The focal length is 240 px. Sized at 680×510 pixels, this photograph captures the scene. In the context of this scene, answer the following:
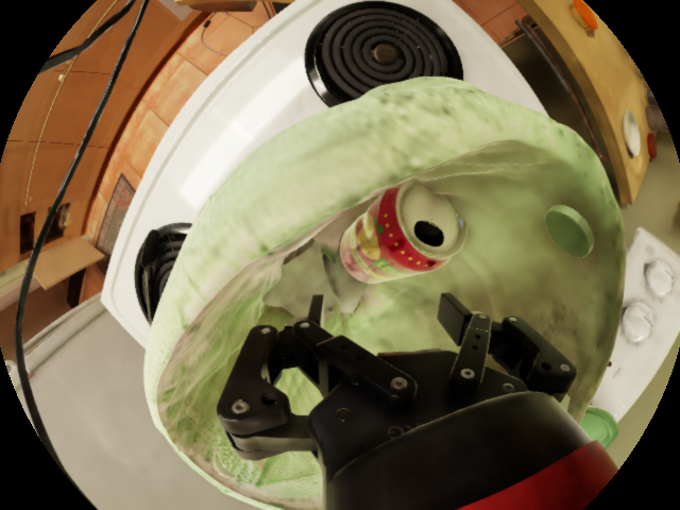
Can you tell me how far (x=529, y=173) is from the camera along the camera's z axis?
0.08 m

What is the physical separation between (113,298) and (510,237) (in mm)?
552

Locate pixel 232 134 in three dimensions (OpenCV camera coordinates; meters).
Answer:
(-0.124, -0.139, 0.236)

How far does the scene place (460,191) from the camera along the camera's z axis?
0.422ft

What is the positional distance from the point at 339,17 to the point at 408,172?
293mm

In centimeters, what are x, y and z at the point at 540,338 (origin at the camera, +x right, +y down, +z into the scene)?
(9.9, 4.1, 8.6)

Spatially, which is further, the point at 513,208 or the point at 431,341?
the point at 431,341

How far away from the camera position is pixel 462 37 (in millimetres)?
195

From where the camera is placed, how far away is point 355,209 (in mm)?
248

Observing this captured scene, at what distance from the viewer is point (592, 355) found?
0.239 ft

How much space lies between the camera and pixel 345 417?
2.40 inches

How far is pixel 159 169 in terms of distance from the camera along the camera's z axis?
239 mm

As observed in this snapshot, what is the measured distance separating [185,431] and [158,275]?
0.783 feet

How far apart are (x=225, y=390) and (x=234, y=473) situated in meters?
0.14

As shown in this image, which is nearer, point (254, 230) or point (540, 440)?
point (540, 440)

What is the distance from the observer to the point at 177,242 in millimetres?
265

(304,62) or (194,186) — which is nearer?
(304,62)
